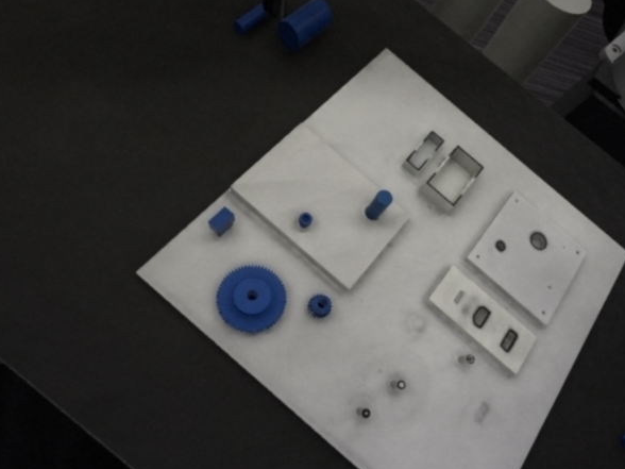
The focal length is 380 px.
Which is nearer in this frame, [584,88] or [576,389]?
[576,389]

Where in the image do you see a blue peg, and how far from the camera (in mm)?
(372, 214), 373 mm

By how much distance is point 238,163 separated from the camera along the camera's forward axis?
402 millimetres

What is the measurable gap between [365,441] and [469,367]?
0.411 feet

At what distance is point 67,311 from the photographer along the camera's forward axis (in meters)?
0.33

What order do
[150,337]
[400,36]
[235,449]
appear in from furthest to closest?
[400,36], [150,337], [235,449]

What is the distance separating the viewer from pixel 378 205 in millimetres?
354

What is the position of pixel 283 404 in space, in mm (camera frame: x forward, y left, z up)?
(329, 25, -150)

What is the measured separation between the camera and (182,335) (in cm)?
33.6

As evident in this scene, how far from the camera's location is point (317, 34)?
1.520 feet

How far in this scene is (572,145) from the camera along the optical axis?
48.9cm

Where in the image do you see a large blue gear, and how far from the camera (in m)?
(255, 315), 0.334 m

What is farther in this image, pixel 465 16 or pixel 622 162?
pixel 465 16

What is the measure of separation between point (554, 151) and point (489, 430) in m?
0.35

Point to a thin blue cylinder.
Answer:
(258, 16)

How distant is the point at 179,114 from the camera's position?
1.346 ft

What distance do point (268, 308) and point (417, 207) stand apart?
0.19 meters

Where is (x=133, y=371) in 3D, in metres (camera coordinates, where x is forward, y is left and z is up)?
(0.321, 0.148, -0.115)

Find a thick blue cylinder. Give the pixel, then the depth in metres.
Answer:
(293, 32), 0.437 metres

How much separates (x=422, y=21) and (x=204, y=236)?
402mm

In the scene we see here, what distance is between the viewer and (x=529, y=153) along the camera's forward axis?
47.2 cm

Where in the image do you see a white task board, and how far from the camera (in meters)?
(521, 298), 0.385 meters
